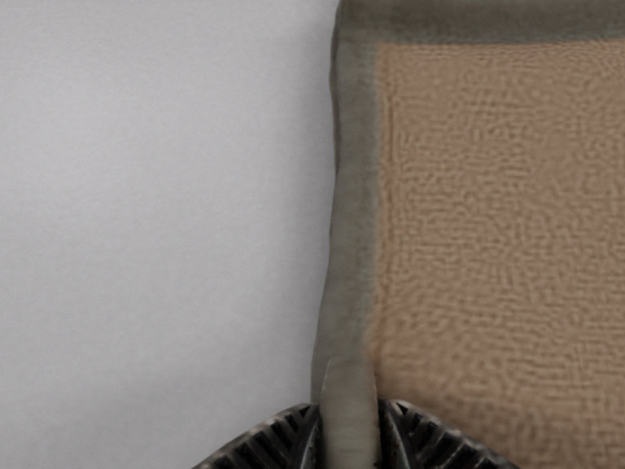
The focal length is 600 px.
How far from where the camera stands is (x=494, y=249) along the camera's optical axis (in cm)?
12.9

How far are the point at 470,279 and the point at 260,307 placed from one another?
0.05 meters

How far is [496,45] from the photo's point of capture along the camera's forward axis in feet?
0.52

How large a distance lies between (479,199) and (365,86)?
0.142 ft

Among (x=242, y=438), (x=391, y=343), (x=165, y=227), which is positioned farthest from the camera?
(x=165, y=227)

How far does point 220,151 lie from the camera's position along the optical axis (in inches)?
6.93

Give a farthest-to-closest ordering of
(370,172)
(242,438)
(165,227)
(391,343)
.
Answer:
(165,227) > (370,172) > (391,343) > (242,438)

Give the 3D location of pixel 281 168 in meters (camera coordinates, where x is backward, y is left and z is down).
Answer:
(-0.172, 0.009, -0.019)

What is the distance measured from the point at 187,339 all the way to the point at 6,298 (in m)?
0.05

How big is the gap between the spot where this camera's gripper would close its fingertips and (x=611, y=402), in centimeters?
5.4

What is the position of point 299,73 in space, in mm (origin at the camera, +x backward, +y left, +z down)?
(-190, 4, -51)

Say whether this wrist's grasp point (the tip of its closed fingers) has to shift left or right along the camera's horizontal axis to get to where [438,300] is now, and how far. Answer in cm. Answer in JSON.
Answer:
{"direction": "right", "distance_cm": 1.9}

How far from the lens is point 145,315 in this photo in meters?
0.15

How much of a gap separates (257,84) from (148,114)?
0.114ft

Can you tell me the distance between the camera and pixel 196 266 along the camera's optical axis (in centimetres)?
15.8

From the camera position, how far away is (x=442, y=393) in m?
0.11

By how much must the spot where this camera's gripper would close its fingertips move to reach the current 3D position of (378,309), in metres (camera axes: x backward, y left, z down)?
(-0.017, -0.007, -0.019)

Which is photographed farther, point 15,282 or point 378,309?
point 15,282

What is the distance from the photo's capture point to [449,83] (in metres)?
0.15

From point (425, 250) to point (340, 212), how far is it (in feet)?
0.07

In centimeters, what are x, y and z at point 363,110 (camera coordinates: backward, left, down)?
(-14.9, -1.3, -3.1)

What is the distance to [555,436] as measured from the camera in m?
0.11

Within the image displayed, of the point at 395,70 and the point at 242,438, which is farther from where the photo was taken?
the point at 395,70

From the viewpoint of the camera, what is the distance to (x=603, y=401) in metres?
0.12

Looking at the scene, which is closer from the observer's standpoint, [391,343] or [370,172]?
[391,343]

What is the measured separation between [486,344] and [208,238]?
80mm
